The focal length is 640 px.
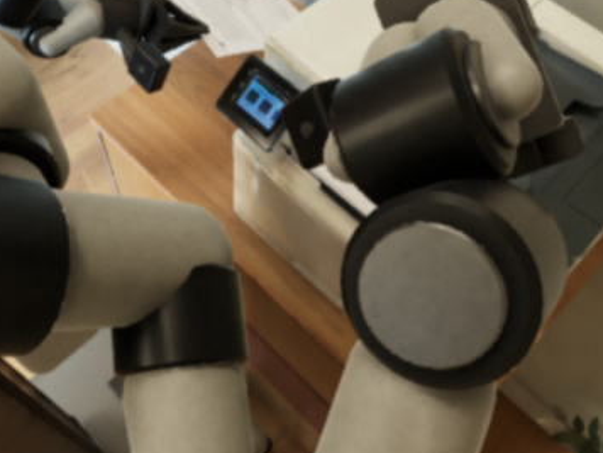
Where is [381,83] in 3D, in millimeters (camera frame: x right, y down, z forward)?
(28, -51, 228)

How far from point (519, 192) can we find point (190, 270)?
22.0 cm

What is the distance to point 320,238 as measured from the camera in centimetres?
82.1

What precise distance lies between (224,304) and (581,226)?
1.475ft

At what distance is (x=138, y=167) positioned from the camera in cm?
102.9

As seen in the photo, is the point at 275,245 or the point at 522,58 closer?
the point at 522,58

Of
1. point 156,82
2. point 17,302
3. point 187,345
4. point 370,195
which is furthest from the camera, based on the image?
point 156,82

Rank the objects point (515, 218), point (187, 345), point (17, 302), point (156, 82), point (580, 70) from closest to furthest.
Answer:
point (515, 218), point (17, 302), point (187, 345), point (156, 82), point (580, 70)

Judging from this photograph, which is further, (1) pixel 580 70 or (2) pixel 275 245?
(2) pixel 275 245

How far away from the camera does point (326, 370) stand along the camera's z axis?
38.99 inches

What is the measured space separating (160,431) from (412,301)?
225 mm

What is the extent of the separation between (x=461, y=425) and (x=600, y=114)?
64.8 cm

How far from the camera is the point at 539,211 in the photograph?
0.222 meters

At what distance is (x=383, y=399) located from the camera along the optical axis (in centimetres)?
21.7

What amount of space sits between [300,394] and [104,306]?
2.957 feet

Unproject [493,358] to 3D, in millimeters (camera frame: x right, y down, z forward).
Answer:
(57, 39, 194)

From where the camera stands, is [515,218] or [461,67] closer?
[515,218]

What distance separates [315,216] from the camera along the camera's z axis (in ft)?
2.594

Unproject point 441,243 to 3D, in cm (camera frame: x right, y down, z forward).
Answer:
(4.1, 0.5, 19.2)

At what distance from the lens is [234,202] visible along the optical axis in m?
0.967

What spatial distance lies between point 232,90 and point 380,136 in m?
0.540

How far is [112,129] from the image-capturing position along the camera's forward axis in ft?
3.394

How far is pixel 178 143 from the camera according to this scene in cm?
103.4
